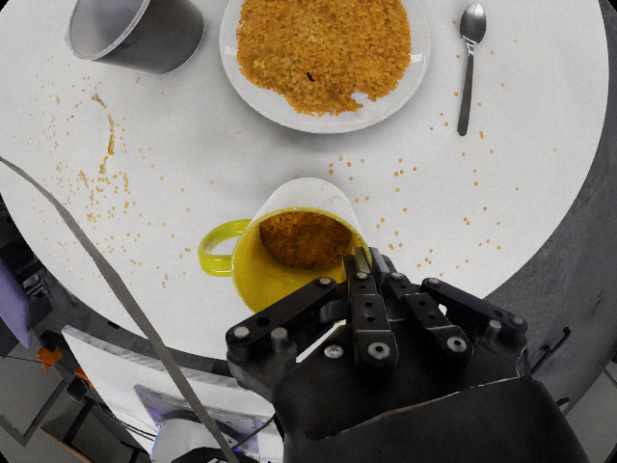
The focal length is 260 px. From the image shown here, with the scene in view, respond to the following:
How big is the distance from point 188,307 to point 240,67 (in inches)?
11.12

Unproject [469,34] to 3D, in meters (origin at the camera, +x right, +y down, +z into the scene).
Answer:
(0.164, -0.200, 0.175)

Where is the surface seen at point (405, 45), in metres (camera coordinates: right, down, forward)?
(0.087, -0.167, 0.182)

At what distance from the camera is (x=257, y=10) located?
16.9 cm

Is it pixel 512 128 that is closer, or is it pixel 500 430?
pixel 500 430

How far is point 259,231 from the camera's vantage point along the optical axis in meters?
0.20

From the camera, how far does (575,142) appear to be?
8.01 inches

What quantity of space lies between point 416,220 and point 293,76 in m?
0.18

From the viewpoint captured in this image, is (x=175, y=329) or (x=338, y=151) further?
(x=175, y=329)

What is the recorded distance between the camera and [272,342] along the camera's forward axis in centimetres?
8.4

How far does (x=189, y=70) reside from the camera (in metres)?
0.20

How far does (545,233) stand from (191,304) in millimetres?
482

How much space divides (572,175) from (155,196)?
53.0cm

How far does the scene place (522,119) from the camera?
20.5 cm

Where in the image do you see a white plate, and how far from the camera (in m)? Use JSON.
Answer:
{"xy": [227, 40], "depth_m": 0.179}

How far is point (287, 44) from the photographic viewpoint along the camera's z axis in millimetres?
184

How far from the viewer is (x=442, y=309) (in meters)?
0.29

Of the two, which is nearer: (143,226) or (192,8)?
(192,8)

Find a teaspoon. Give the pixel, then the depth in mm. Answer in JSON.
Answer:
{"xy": [470, 19], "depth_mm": 164}
